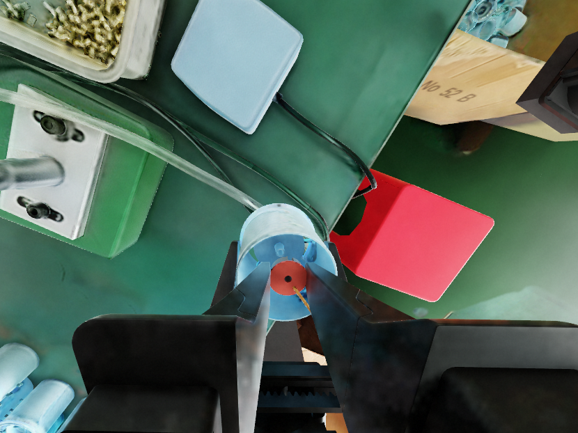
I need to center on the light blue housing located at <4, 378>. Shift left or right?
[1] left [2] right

[1]

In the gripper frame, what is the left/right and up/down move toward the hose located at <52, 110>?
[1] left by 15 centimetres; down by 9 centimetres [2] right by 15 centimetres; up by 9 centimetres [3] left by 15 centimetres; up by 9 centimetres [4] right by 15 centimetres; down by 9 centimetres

[3]

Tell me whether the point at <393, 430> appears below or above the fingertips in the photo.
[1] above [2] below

[2]

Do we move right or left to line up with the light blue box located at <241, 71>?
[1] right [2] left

[2]

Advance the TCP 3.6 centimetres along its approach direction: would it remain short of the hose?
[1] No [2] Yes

[2]

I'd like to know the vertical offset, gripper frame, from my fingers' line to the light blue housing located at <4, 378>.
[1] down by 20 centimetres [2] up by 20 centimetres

[1]

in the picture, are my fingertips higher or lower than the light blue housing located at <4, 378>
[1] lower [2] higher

[2]

